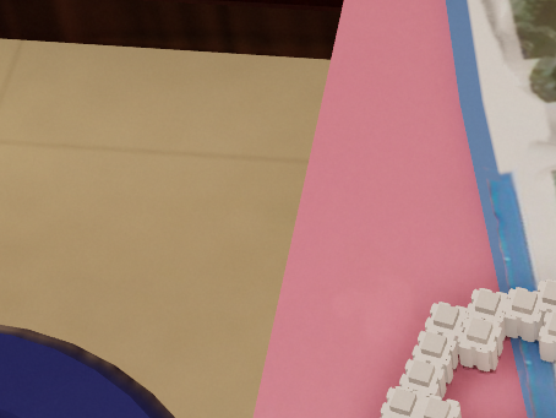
the white open block ring at [470, 331] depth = 241 millimetres
the point at [518, 120] distance to camera = 276 millimetres
true distance the point at [301, 10] to the white open block ring at [470, 331] = 836 millimetres
